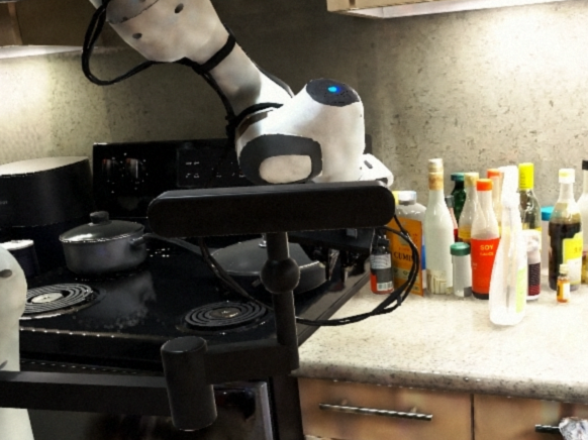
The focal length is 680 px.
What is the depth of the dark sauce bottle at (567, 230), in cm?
136.0
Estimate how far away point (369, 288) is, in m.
1.55
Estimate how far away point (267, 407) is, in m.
1.14
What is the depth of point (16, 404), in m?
0.55
